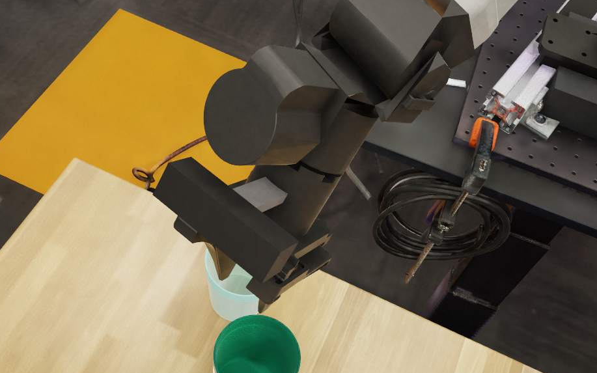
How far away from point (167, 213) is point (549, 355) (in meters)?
1.097

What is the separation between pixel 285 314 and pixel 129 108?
1142 mm

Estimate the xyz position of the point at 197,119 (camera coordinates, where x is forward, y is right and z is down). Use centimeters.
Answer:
(179.4, -24.7, -16.4)

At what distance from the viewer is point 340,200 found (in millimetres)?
1730

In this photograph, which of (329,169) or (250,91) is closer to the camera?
(250,91)

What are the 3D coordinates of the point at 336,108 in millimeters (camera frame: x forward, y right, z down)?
(441, 23, -47)

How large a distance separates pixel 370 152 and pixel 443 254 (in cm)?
87.7

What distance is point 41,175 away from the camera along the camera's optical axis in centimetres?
163.6

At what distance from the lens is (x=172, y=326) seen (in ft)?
2.402

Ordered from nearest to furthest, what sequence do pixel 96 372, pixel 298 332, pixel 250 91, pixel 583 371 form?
pixel 250 91 → pixel 96 372 → pixel 298 332 → pixel 583 371

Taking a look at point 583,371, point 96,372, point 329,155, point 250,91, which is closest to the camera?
point 250,91

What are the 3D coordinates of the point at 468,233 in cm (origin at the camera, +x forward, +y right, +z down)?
(95.9, 22.2, 6.1)

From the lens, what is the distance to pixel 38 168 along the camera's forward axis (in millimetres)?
1644

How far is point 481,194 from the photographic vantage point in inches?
32.68

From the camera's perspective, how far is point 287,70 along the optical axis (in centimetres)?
41.4

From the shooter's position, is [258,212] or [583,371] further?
[583,371]

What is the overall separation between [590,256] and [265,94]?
153.5cm

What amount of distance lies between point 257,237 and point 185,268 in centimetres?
35.7

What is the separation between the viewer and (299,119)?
16.96 inches

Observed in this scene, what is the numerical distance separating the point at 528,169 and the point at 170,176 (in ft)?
1.661

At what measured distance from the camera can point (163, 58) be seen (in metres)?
1.885

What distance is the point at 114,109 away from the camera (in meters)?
1.770

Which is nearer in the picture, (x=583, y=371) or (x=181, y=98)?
(x=583, y=371)
